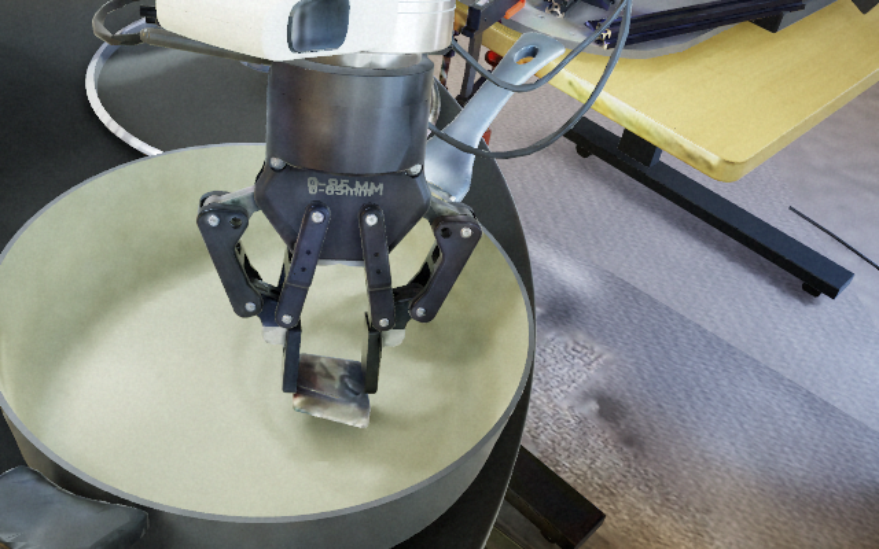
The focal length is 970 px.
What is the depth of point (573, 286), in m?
1.825
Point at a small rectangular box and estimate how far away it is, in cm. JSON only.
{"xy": [337, 389], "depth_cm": 50.4}
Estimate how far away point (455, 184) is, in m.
0.606
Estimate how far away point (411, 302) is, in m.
0.486
